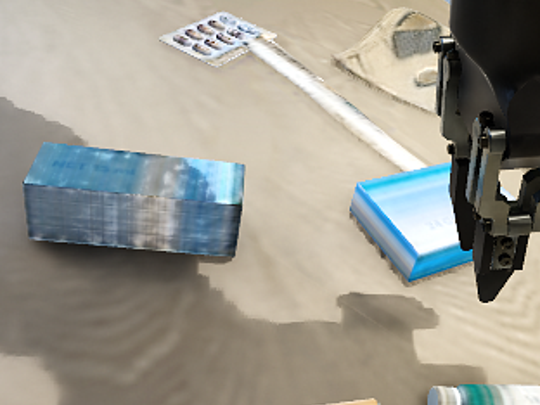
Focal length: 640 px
### Distance of the straw near (359, 125) from the lens? Report lengths in centimetres. Reply in plain English.
51.3 cm from the camera.

### What depth does the camera see the silver blister pack near (208, 37) at? Report lengths in centimetres. Reply in plain English.
Around 60.0 cm.

### Where along the depth axis is the spot at (257, 329), counting from the camera? Report lengths in centimetres. Reply in plain English.
Around 35.3 cm.

### how far away is the straw near (359, 125) from the silver blister pack near (208, 37)
Report lengths in centimetres. Reply in plain English.
Roughly 18.2 cm in a straight line.

